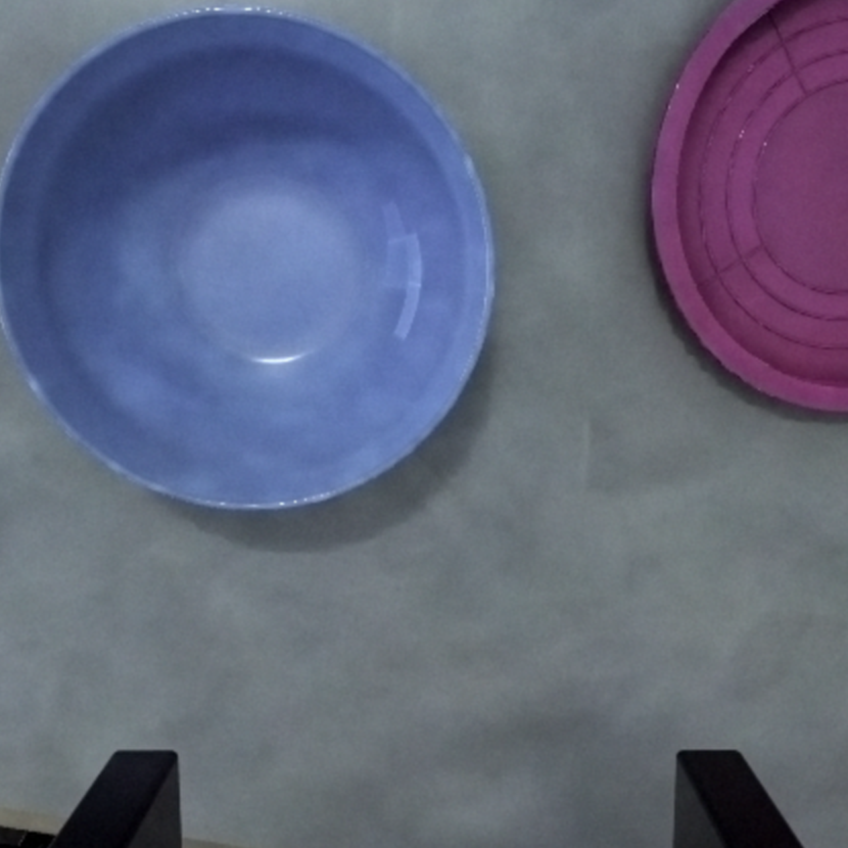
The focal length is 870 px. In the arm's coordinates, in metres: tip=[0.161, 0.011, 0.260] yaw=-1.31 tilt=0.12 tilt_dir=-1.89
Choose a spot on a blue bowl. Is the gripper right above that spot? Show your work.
Blue bowl: at (254, 342)
Spot straight below the gripper: (365, 430)
Error right in the image ~ -0.041 m
Error up in the image ~ 0.029 m
Image right, in the arm's axes = (cos(yaw), sin(yaw)) = (cos(-1.31), sin(-1.31)) = (0.258, -0.966)
Image up, in the arm's axes = (-sin(yaw), cos(yaw)) = (0.966, 0.258)
Move = error right * image right + error up * image up = -0.041 * (0.258, -0.966) + 0.029 * (0.966, 0.258) = (0.017, 0.047) m
New position = tip + move = (0.161, 0.011) + (0.017, 0.047) = (0.178, 0.058) m
Distance to move = sqrt(0.017**2 + 0.047**2) = 0.050 m
Lined up (within 0.02 m)? 0.050 >= 0.02, so no
